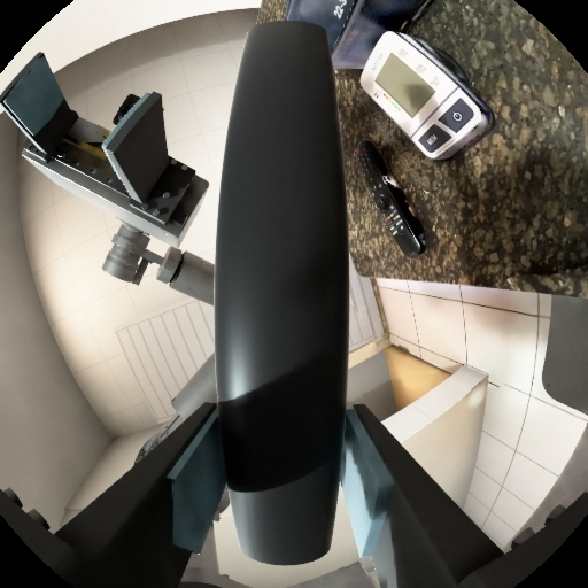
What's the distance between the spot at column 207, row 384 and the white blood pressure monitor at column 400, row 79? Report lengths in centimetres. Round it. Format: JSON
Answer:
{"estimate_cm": 43}
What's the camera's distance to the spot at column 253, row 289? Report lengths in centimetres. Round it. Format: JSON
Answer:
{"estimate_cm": 6}
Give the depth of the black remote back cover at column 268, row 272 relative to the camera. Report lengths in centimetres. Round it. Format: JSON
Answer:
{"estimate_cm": 6}
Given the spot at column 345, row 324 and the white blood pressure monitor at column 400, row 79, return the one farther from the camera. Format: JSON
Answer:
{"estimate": "white blood pressure monitor at column 400, row 79"}
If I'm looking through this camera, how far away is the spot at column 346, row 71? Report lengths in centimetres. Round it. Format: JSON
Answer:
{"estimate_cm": 28}
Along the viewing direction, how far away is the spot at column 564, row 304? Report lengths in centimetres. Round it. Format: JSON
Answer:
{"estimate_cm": 34}
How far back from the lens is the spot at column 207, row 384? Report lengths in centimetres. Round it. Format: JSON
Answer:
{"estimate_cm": 32}
